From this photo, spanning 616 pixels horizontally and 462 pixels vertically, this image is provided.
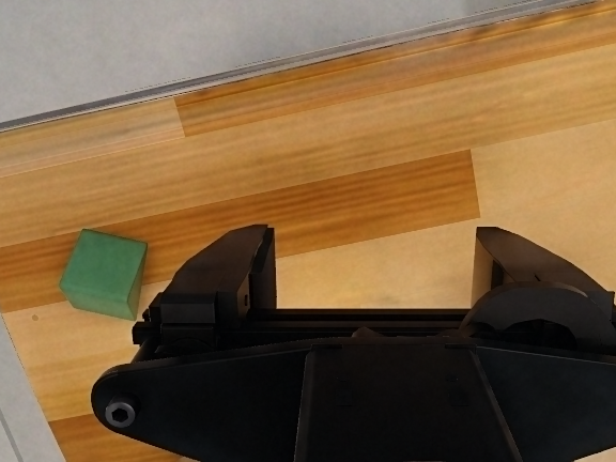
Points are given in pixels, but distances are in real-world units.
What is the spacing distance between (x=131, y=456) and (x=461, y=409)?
0.866ft

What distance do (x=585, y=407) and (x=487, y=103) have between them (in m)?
0.17

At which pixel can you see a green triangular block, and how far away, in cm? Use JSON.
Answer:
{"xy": [107, 260], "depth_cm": 26.1}

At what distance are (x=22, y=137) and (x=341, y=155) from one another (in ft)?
0.44

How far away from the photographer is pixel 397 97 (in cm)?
24.2

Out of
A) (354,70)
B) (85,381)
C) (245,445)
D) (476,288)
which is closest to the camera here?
(245,445)

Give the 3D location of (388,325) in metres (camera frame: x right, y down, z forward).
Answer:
(0.016, 0.019, 0.117)

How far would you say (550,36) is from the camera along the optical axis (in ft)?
0.76

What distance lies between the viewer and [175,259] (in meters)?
0.27

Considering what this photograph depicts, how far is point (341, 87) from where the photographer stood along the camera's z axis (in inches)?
9.53

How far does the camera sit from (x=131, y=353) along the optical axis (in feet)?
0.94

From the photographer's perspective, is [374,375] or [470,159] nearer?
[374,375]

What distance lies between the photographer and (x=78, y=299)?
0.27 meters

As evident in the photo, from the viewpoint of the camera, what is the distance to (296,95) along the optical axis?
0.24 meters

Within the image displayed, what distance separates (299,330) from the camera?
0.385 ft

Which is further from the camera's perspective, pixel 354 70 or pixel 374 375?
pixel 354 70

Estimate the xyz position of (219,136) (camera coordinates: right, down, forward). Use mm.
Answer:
(-37, -39, 252)
